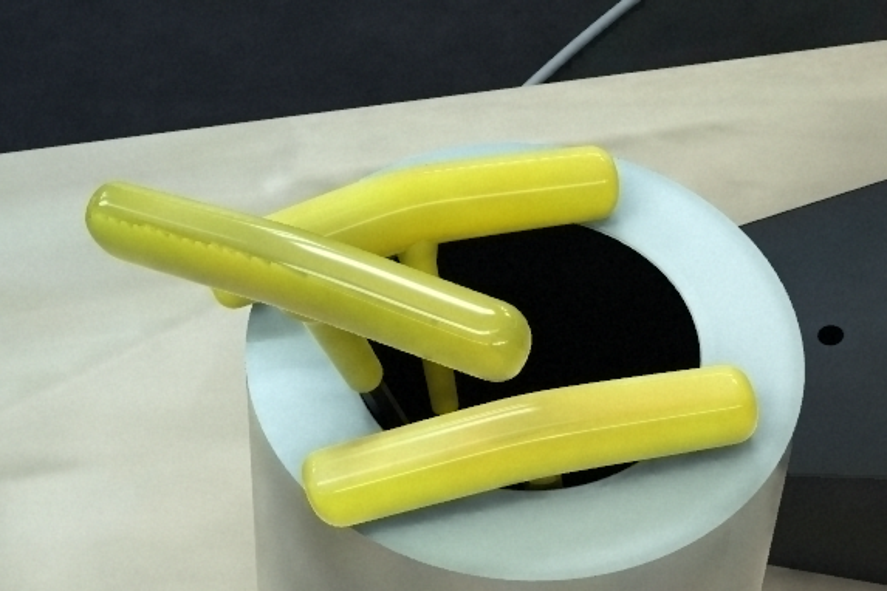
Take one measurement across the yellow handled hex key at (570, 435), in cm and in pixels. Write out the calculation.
Real size: about 7.9 cm
Opposite edges: (305, 489), (755, 399)
Size in pixels = sqrt((755 - 305)^2 + (489 - 399)^2) = 459 px
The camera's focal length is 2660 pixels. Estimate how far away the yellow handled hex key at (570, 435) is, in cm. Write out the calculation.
Depth = focal length * real size / size in pixels = 2660 * 7.9 / 459 = 45.8 cm
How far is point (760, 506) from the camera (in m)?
0.469
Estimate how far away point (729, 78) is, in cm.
74.1
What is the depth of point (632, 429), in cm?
45.0
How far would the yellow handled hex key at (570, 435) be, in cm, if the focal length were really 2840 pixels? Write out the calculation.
Depth = focal length * real size / size in pixels = 2840 * 7.9 / 459 = 48.9 cm
